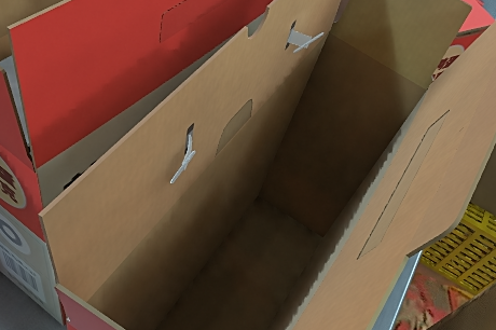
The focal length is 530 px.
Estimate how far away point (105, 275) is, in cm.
23.9
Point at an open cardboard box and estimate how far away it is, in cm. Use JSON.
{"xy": [243, 216], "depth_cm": 54.6}
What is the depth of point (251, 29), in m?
0.373
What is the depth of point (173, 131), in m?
0.221
